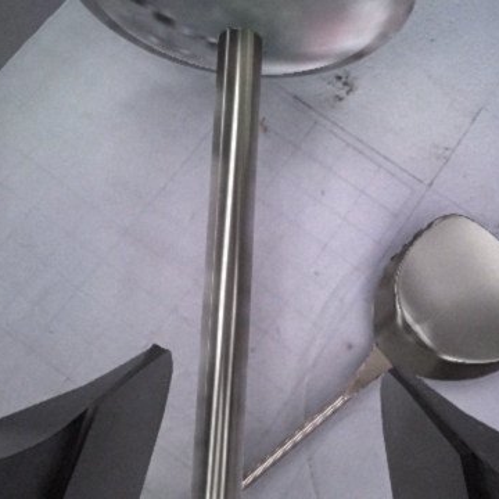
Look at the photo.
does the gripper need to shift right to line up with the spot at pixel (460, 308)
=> Yes.
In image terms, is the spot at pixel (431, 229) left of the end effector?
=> No.
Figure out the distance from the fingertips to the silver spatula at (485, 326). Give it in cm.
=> 15.7 cm.
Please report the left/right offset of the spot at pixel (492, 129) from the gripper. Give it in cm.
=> Right: 12.0 cm.
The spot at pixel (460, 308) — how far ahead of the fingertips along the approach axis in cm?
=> 8.9 cm.
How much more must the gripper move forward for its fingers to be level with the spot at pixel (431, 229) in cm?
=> 11.4 cm.
